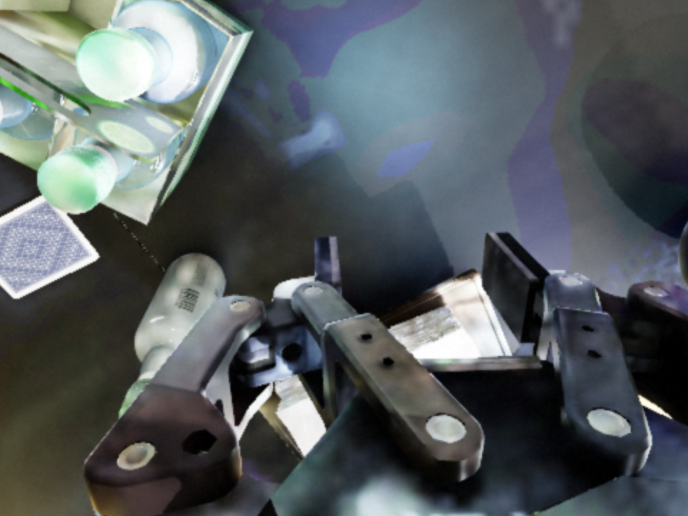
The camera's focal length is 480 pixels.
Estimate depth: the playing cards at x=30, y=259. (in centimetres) 38.5cm
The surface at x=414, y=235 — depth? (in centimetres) 40.6cm
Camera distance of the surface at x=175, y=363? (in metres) 0.098m
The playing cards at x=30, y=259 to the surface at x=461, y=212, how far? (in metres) 0.353m
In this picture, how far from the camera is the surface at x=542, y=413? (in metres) 0.087m
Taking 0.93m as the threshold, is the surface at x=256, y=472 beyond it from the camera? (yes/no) no
